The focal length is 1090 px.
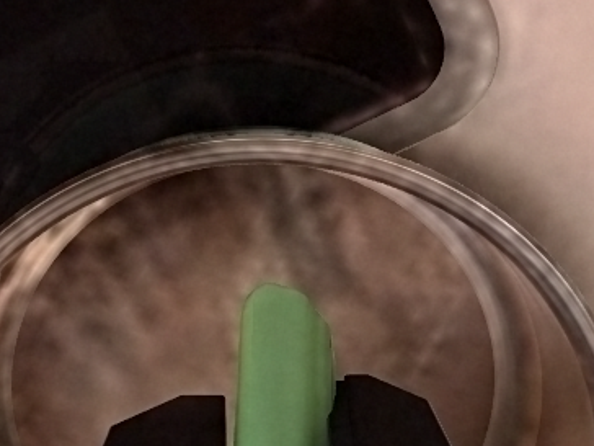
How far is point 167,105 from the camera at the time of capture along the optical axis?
0.157 m

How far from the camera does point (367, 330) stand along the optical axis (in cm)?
17.0

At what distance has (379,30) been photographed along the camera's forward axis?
15.6 cm

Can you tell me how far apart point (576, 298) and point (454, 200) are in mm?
20

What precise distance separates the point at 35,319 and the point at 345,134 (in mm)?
54

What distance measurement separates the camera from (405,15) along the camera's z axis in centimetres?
15.5

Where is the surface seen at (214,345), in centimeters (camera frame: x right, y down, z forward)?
(-1.3, 1.9, 16.9)

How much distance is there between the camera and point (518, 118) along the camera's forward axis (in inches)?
6.57

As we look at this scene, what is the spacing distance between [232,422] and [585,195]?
65 millimetres

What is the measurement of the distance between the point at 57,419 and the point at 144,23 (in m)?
0.064

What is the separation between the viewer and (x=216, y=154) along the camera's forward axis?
0.129 metres

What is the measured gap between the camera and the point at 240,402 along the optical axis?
11.6cm

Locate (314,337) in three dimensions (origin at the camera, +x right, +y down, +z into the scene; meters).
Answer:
(0.002, 0.012, 0.116)

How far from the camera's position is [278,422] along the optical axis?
4.57 inches

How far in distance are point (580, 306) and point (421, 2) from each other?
0.048 meters

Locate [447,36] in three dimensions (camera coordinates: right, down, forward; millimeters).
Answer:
(22, -27, 157)

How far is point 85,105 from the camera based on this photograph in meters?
0.156

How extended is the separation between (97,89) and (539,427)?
0.084 meters
